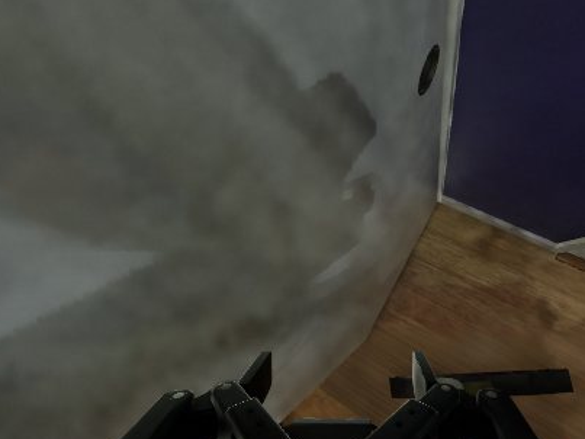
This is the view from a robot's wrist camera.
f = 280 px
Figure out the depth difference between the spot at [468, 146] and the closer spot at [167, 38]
about 47.4 cm
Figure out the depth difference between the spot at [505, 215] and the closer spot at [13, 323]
about 74.1 cm
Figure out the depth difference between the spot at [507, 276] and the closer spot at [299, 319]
about 57.4 cm
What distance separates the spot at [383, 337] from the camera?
about 115.4 cm
